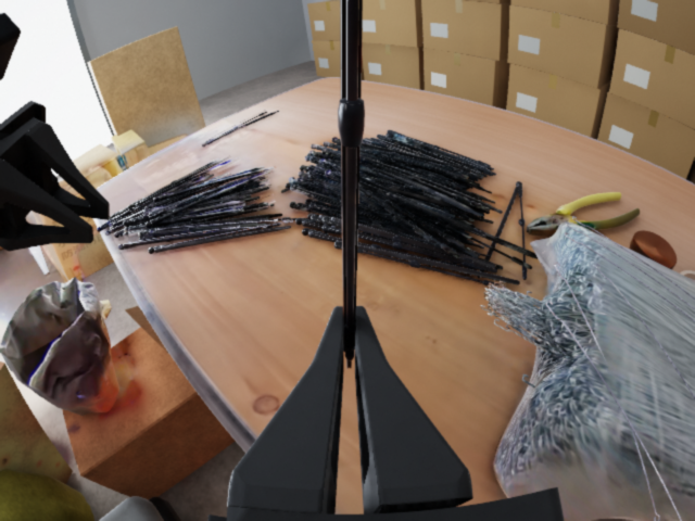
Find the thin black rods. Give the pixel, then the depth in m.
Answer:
(245, 208), 0.441 m

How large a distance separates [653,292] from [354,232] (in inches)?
9.53

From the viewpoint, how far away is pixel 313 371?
92 millimetres

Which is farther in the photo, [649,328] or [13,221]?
[649,328]

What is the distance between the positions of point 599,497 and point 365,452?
0.156 meters

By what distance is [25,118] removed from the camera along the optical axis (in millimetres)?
160

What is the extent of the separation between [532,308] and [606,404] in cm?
8.3

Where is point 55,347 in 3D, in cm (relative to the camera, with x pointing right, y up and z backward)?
(-47.8, -14.3, -43.1)

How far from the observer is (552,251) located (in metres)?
0.287

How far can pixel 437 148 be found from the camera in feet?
1.651

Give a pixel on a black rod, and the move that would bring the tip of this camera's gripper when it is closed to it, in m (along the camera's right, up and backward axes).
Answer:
[350, 169], offset (0.000, 0.041, 0.056)

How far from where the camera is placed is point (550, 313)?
207 mm

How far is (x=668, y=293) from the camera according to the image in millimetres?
187

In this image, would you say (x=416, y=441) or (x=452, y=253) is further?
(x=452, y=253)

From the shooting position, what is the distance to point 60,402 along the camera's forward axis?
485mm

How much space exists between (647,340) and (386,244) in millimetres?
260

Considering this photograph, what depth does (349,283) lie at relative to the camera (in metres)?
0.102

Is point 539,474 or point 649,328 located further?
point 649,328

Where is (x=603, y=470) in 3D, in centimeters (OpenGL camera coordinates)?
(13.9, -11.5, -13.4)

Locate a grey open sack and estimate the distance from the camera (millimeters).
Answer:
[73, 366], 448 millimeters
